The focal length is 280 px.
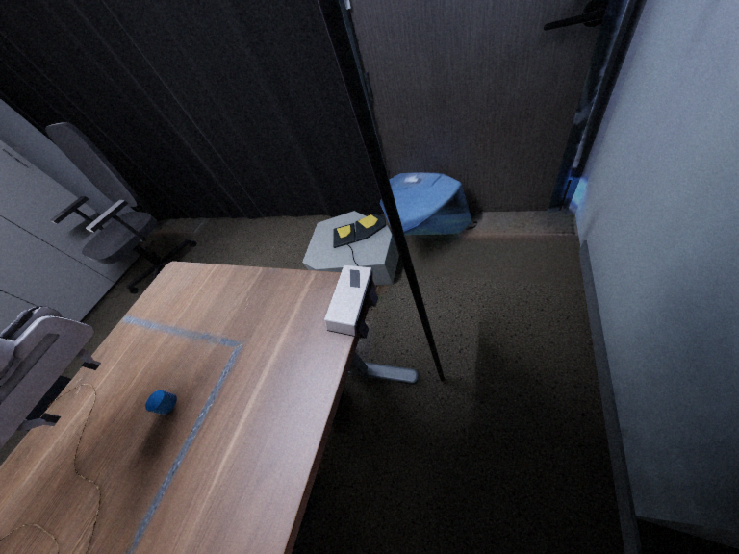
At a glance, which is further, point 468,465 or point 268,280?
point 468,465

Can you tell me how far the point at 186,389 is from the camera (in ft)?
1.982

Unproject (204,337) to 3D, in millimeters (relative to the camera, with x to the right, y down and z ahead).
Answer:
(-400, 146, 679)

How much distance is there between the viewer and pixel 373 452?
1.191 m

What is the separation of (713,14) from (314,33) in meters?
1.306

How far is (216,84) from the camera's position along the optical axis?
5.159ft

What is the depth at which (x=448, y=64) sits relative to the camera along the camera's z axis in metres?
1.243

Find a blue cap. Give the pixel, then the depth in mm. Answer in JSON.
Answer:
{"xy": [157, 401], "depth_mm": 564}

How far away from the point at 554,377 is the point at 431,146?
1287mm

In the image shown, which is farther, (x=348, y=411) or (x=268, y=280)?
(x=348, y=411)

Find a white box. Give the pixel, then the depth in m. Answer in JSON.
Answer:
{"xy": [355, 295], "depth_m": 0.574}

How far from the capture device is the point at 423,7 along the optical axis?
3.654ft

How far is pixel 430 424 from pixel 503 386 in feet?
1.163

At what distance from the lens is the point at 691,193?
69.4cm

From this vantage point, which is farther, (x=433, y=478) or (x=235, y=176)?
(x=235, y=176)

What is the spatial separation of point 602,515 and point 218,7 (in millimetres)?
2496

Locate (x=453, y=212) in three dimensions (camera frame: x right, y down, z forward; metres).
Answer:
(0.475, -0.367, 1.582)

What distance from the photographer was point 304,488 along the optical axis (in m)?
0.434

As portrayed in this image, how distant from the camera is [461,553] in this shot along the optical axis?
94.5 centimetres
